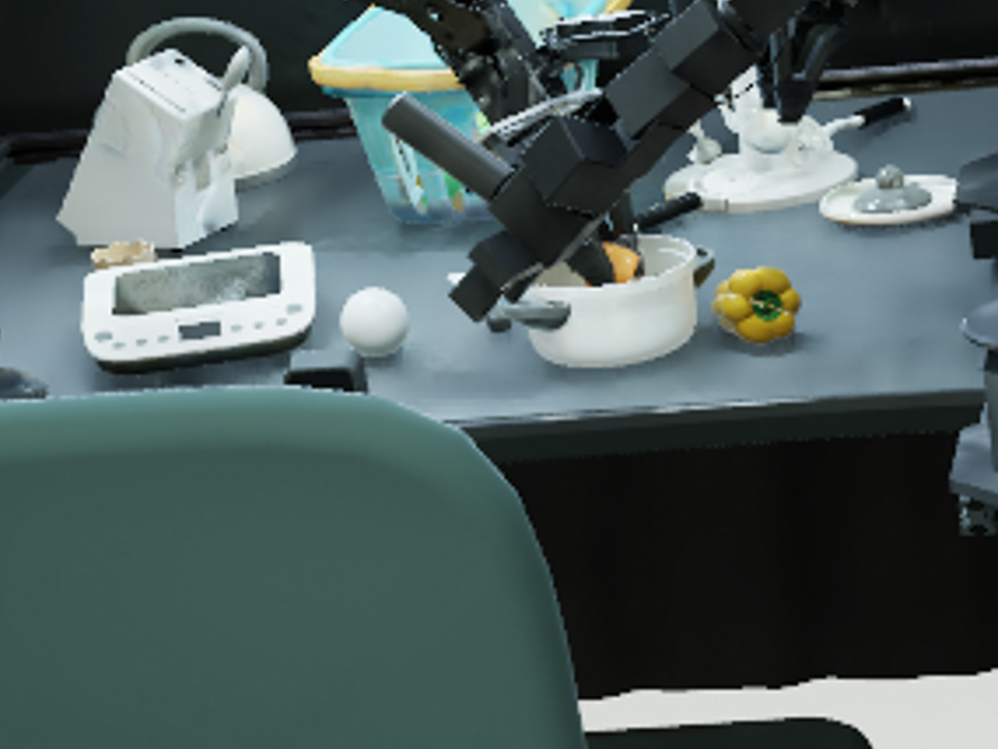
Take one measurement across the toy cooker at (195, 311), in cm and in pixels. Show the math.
Real span ≈ 15.4 cm
Edges: (80, 328), (314, 295)
Apparent span = √((314 - 80)² + (328 - 295)²) = 236 px
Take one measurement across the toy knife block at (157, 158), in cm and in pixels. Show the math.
Real span ≈ 11.2 cm
Edges: (91, 133), (234, 189)
Apparent span = √((234 - 91)² + (189 - 133)²) = 154 px
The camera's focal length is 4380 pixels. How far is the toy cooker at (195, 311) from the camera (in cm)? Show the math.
Distance = focal length · real span / apparent span = 4380 · 15.4 / 236 = 285.8 cm
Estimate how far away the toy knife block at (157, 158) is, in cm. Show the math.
Distance = focal length · real span / apparent span = 4380 · 11.2 / 154 = 318.5 cm
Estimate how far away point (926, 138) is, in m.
3.25
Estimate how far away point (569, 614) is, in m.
3.59
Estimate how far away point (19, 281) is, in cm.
313.2
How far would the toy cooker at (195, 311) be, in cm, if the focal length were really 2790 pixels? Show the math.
Distance = focal length · real span / apparent span = 2790 · 15.4 / 236 = 182.1 cm
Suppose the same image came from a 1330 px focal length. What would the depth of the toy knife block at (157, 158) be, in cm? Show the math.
Distance = focal length · real span / apparent span = 1330 · 11.2 / 154 = 96.7 cm
